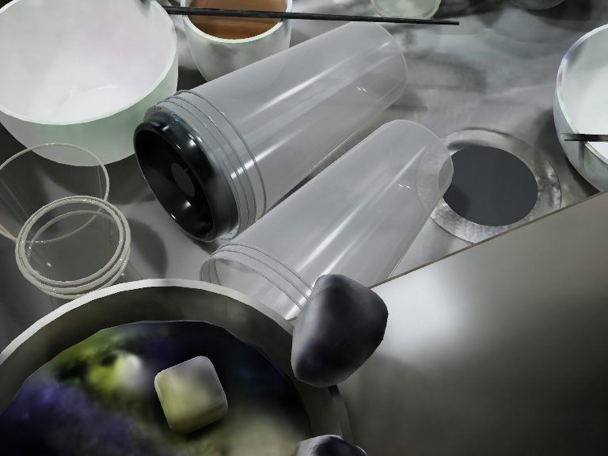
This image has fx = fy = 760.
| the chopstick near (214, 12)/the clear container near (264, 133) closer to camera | clear container |
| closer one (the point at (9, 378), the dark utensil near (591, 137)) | point at (9, 378) |
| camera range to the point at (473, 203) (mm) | 573 |
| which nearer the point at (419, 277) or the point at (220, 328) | point at (220, 328) |
